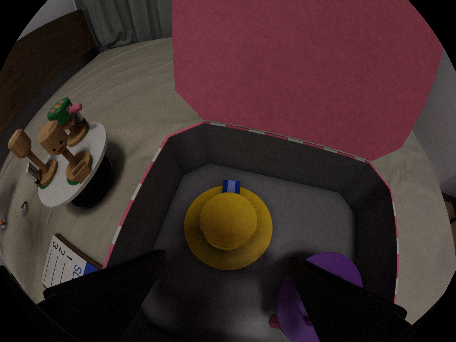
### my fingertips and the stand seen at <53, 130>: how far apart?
The gap is 23.3 cm.

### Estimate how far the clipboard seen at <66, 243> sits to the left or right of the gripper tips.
29.6 cm left or so.

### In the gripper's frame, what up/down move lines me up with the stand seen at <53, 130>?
Move 10.3 cm up.

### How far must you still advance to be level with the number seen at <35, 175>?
About 6.2 cm along the axis.

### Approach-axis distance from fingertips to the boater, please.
Roughly 5.8 cm ahead of the tips.

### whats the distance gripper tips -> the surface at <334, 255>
It's 8.4 cm.

